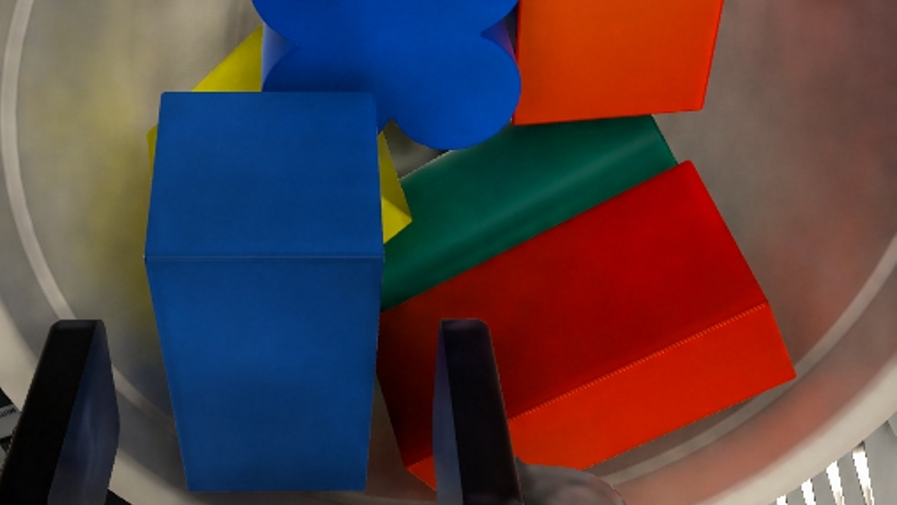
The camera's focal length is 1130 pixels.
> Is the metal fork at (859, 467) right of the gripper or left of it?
right
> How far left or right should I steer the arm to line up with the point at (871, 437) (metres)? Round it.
right by 0.13 m
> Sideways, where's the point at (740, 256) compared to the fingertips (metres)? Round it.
right by 0.07 m
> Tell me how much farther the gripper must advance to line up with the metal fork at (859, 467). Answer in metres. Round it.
0.06 m
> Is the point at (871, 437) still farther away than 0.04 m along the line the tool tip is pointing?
yes
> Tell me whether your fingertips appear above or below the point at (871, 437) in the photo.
above
